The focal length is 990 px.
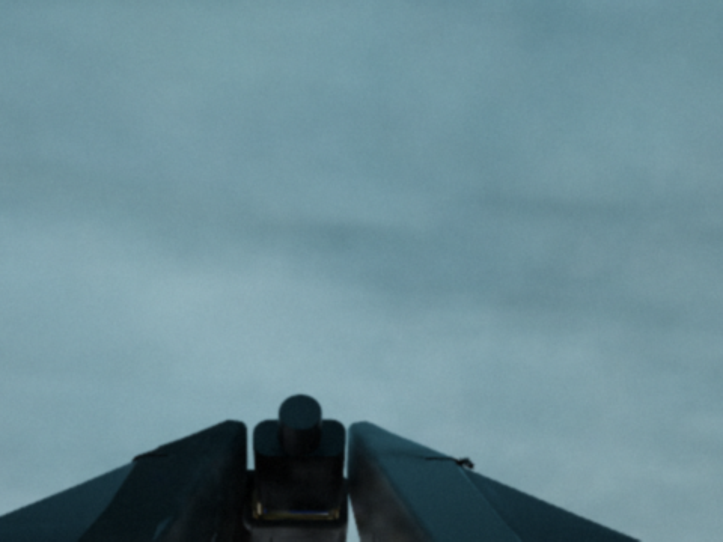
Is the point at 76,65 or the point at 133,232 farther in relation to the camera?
the point at 133,232

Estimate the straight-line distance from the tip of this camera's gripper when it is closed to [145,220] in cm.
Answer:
5.5

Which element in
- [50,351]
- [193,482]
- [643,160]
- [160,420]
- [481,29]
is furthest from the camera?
[160,420]

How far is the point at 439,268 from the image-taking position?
198mm

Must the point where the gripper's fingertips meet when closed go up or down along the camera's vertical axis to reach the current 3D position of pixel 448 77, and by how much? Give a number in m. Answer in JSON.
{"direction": "up", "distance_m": 0.060}

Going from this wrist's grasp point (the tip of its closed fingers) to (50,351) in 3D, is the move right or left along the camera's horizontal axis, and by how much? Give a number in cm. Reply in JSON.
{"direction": "left", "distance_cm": 5.8}

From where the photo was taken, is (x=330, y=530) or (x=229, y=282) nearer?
(x=330, y=530)

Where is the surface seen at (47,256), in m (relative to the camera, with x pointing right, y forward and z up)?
(-0.061, 0.193, 0.003)

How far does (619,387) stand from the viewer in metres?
0.234

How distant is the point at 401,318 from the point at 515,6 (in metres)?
0.080

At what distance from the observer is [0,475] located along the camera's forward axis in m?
0.260

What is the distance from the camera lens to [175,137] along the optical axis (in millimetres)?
169

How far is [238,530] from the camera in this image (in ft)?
0.537

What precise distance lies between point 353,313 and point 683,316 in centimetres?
7.1

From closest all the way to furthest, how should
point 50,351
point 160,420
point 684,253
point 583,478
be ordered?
1. point 684,253
2. point 50,351
3. point 160,420
4. point 583,478

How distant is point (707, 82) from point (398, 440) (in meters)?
0.077

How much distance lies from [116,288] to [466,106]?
8.2cm

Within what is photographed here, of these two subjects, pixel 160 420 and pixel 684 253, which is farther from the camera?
pixel 160 420

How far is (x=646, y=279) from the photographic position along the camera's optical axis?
202 millimetres

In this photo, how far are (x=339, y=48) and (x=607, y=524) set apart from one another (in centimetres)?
19.1

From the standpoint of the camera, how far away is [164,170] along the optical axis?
0.175 meters

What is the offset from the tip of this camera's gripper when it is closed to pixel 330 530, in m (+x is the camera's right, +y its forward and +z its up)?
(0.005, 0.004, -0.014)

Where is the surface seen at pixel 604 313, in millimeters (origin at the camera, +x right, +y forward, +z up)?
(52, 211, -9)

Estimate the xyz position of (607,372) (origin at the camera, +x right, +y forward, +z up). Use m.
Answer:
(0.057, 0.229, -0.023)

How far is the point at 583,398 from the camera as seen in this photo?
0.778 feet

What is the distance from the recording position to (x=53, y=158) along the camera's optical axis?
0.565ft

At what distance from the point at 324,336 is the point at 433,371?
0.028m
